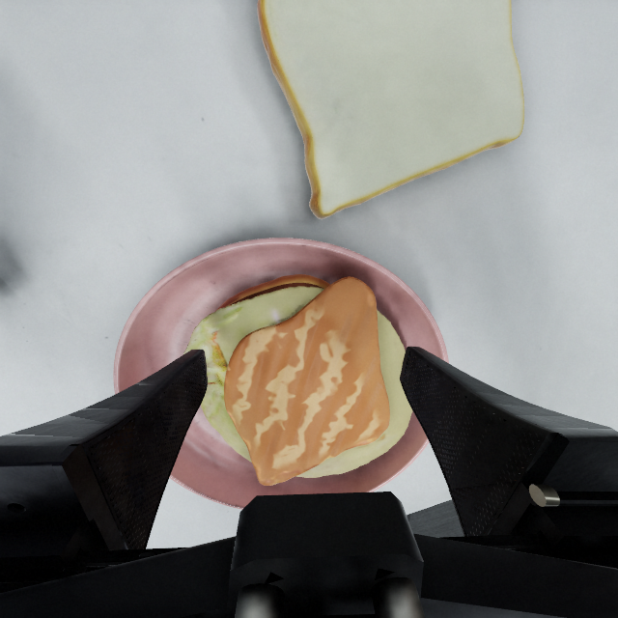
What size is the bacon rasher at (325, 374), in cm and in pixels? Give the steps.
Real span ≈ 10.7 cm
Opposite edges: (230, 417), (379, 350)
Span in the image = √((379 - 230)² + (417 - 350)²) = 163 px
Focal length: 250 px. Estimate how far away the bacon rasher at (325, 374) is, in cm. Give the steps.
Distance from the camera = focal length · real span / span in the image = 250 · 10.7 / 163 = 16.4 cm
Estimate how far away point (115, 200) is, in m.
0.145
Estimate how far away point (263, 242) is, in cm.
12.2
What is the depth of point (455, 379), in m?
0.091
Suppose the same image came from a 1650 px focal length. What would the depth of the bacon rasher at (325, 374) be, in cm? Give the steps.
Distance from the camera = focal length · real span / span in the image = 1650 · 10.7 / 163 = 108.3 cm
